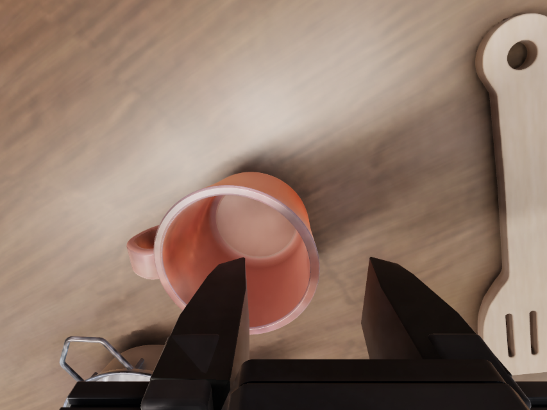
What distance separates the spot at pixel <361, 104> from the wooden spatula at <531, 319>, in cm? 12.4 cm.
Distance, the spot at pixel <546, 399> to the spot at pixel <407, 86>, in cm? 10.7 cm.
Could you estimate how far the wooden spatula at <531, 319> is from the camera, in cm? 15.4 cm.
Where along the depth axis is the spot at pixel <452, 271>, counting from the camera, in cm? 15.7 cm.
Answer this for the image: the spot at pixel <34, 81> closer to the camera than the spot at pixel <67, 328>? Yes.
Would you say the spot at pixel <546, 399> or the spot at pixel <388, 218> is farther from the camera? The spot at pixel <388, 218>.
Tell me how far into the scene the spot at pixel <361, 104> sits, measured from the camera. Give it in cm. 13.7 cm.
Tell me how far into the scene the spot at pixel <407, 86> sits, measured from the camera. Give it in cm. 13.3 cm.
